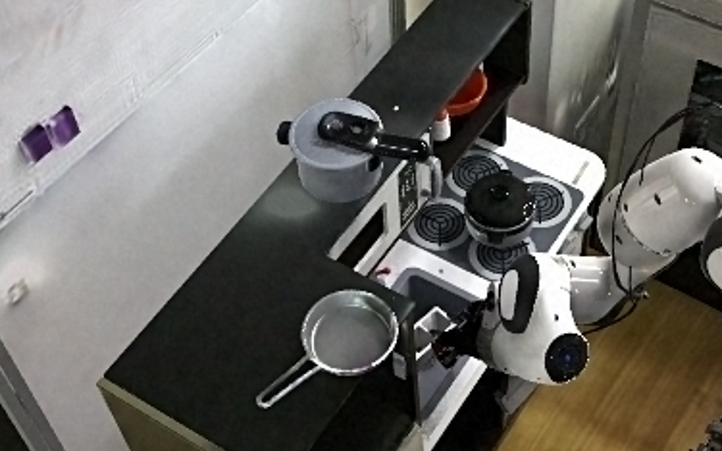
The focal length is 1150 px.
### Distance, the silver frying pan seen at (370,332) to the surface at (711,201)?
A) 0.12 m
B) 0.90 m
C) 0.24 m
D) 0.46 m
D) 0.46 m

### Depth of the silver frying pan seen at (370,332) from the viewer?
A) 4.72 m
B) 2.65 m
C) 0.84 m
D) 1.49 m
D) 1.49 m

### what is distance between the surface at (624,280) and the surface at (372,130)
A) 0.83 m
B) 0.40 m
B) 0.40 m

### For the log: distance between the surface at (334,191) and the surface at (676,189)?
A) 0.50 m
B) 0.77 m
A) 0.50 m

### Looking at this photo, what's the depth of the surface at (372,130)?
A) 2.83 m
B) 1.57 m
B) 1.57 m

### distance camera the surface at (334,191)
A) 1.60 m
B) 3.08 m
A) 1.60 m

